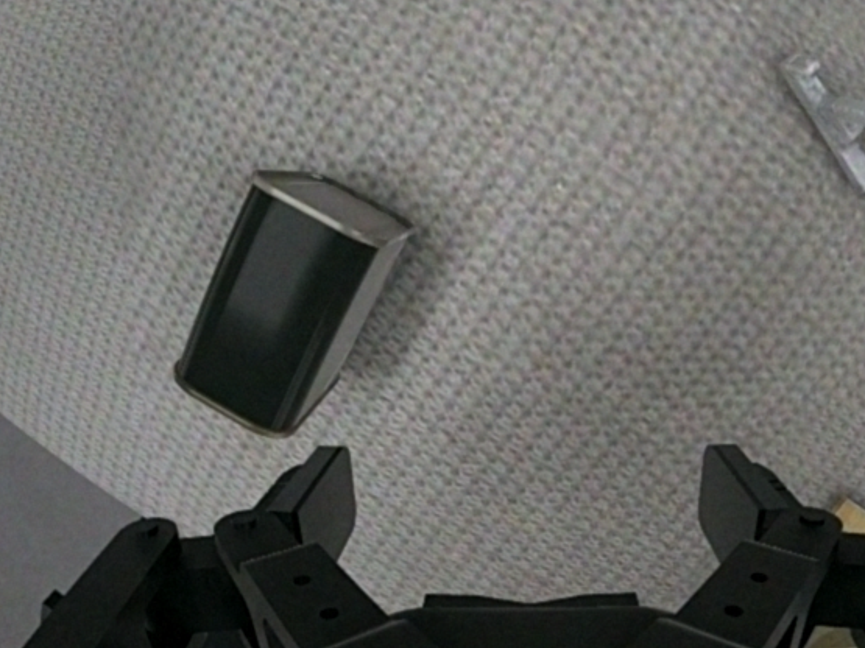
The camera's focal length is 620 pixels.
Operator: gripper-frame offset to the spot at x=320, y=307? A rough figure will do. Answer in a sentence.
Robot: Go 7 centimetres to the left, 3 centimetres up and 6 centimetres forward.
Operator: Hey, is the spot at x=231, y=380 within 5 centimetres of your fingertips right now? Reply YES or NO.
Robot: NO
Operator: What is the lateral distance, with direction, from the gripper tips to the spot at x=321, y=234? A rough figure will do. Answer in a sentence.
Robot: It's 7 centimetres to the left.
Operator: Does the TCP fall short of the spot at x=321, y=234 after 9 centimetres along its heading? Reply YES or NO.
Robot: NO
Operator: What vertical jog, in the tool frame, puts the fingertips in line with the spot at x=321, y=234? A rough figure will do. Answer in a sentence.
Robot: That's 6 centimetres up, gripper frame.
